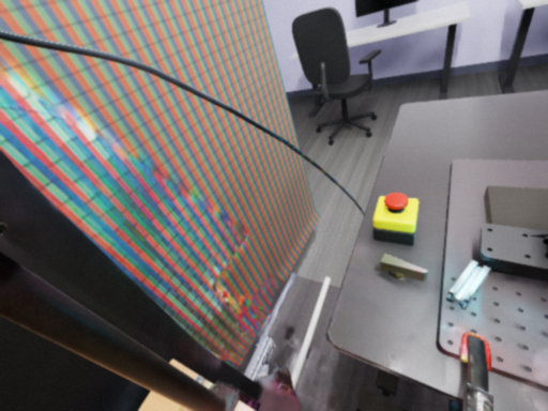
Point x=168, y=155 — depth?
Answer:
67.3 cm.
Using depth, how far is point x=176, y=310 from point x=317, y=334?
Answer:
74.6 cm.
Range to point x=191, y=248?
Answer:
77.3 cm.
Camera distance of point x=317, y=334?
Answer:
121.2 cm.
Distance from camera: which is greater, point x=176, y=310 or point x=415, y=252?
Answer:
Point x=176, y=310.
